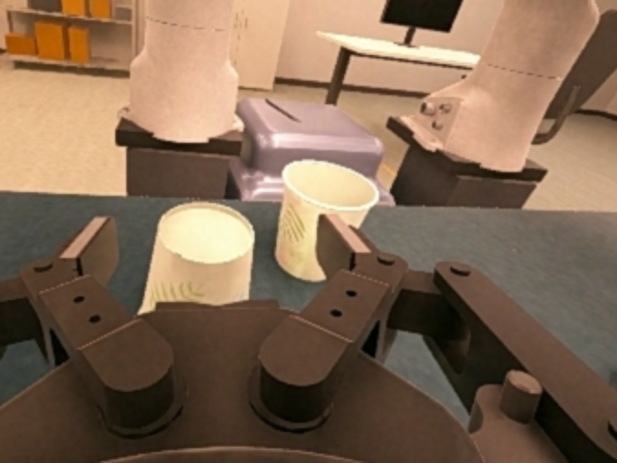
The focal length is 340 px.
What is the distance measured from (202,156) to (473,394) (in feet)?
1.35

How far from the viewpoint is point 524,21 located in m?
0.52

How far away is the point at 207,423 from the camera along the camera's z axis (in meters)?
0.06

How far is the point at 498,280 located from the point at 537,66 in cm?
33.6

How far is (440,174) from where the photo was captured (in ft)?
2.08

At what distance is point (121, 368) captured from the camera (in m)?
0.05

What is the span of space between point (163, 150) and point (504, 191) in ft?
1.77

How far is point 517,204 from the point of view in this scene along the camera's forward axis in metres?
0.67

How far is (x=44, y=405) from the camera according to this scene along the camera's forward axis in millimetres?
54

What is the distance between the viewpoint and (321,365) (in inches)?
2.42

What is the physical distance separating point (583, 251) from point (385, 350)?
46.9cm

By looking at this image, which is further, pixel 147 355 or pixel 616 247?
pixel 616 247

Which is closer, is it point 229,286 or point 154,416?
point 154,416

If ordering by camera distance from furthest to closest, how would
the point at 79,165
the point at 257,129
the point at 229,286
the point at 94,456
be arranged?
the point at 79,165, the point at 257,129, the point at 229,286, the point at 94,456

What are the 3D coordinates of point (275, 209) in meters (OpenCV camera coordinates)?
(-0.047, -0.027, 0.380)

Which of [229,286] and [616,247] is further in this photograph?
[616,247]

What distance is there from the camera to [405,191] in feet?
2.35

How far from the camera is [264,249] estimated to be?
32.1cm

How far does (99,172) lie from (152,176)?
58.37 inches

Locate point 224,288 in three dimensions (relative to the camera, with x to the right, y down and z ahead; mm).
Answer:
(-49, 28, 179)

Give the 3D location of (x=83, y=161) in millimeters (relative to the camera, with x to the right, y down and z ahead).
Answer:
(-1266, -380, 1615)

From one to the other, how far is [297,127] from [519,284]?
333 millimetres

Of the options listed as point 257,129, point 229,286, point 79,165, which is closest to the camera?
point 229,286
